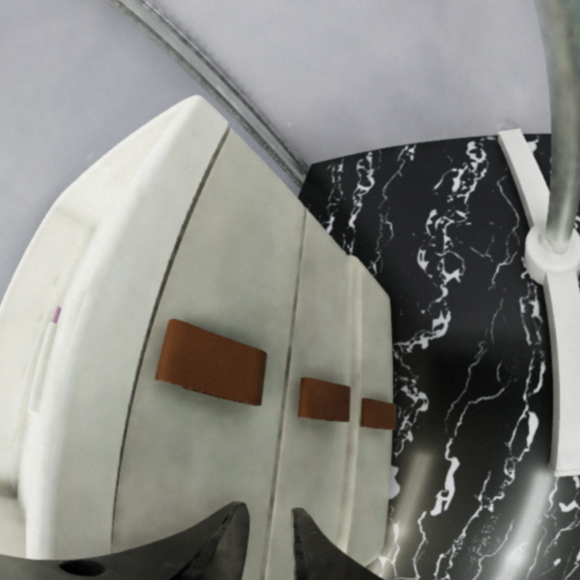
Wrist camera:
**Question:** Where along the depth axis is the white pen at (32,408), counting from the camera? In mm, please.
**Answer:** 128 mm

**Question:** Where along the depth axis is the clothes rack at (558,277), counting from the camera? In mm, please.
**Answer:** 184 mm

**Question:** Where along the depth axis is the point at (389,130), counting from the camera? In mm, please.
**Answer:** 374 mm

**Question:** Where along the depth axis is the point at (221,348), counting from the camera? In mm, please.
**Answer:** 104 mm

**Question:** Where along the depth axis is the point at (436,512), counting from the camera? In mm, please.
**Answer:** 182 mm

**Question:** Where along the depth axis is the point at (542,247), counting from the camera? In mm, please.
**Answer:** 193 mm

